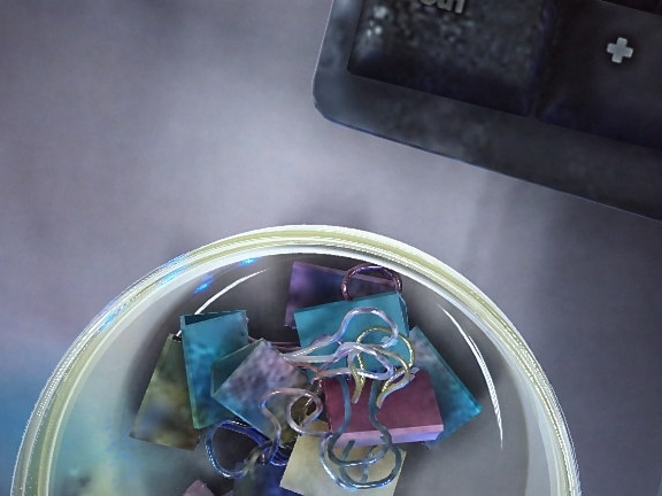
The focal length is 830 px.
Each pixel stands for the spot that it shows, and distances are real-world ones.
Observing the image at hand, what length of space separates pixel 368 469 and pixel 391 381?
0.060 ft

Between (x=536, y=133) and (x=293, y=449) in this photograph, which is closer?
(x=536, y=133)

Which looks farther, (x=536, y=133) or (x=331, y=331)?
(x=331, y=331)

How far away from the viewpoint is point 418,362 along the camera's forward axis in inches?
7.01

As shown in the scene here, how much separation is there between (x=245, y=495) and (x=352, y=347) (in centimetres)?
4.5

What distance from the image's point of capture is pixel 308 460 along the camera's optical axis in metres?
0.171

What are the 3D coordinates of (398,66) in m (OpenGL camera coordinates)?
(0.010, 0.026, -0.119)

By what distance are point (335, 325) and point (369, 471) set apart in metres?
0.031

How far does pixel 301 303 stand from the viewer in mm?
182

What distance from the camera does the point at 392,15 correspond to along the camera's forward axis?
118 mm

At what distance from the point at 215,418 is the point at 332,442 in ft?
0.099

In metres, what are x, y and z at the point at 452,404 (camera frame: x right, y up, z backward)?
(0.026, -0.034, -0.177)

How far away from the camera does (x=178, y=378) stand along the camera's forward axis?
182mm

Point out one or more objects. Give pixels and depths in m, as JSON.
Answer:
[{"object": "binder clip", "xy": [239, 393], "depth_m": 0.170}]

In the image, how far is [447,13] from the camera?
0.386 feet

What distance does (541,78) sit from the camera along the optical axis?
12.0cm

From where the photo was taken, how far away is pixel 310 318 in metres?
0.174
